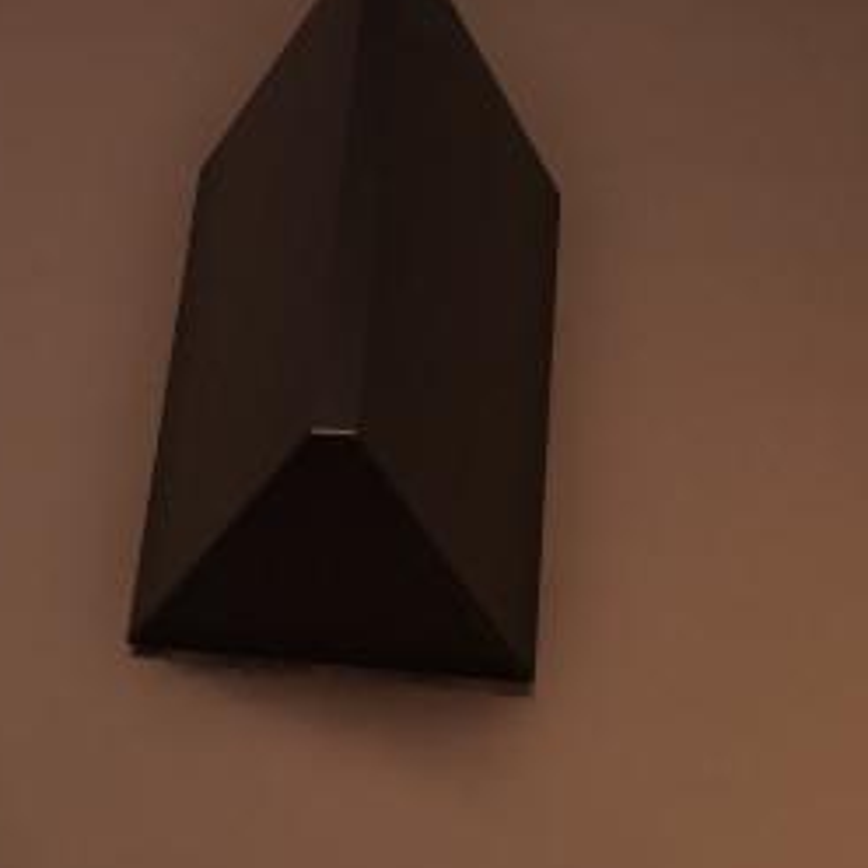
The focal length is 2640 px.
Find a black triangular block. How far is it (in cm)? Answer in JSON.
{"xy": [393, 411], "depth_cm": 18.8}
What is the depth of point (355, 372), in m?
0.18
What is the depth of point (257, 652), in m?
0.21
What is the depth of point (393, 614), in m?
0.20
